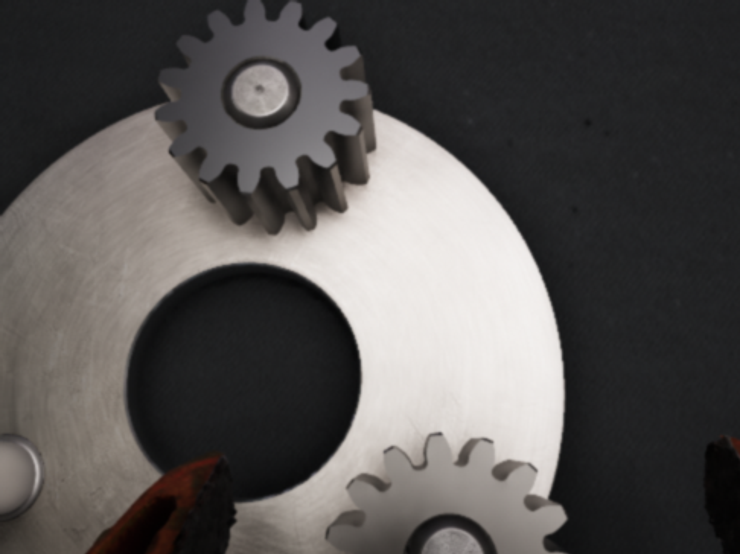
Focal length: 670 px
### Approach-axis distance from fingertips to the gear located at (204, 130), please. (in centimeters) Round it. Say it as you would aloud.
Five centimetres.

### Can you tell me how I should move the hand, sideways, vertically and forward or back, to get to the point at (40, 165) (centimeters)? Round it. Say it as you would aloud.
Left ten centimetres / up three centimetres / forward eight centimetres.

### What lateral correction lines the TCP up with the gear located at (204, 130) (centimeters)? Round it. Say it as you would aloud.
Left five centimetres.

